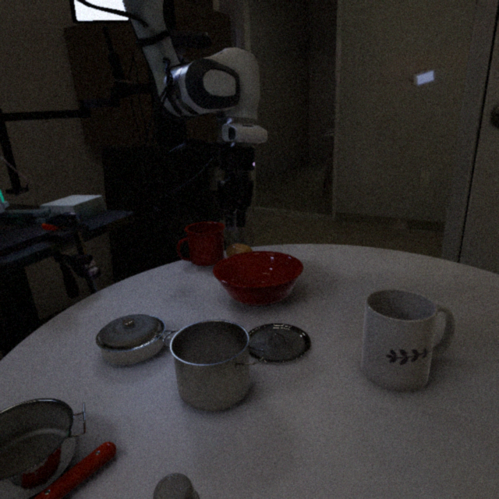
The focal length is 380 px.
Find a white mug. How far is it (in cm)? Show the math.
Position in the image: (403, 348)
Opposite edges: (405, 392), (411, 291)
Size in the image = sqrt((411 - 405)^2 + (392 - 291)^2) = 101 px
Physical size ≈ 12.2 cm
Distance = focal length * physical size / size in the image = 380 * 12.2 / 101 = 45.9 cm
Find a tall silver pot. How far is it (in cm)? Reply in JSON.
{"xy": [199, 374], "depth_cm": 41.4}
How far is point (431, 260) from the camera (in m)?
0.821
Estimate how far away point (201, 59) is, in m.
0.671
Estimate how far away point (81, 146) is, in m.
2.000
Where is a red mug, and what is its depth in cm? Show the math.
Position in the image: (206, 238)
Opposite edges: (177, 243), (223, 244)
Size in the image = sqrt((223 - 177)^2 + (244 - 243)^2) = 46 px
Physical size ≈ 10.1 cm
Distance = focal length * physical size / size in the image = 380 * 10.1 / 46 = 83.4 cm
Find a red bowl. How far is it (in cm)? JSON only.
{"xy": [267, 273], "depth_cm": 74.7}
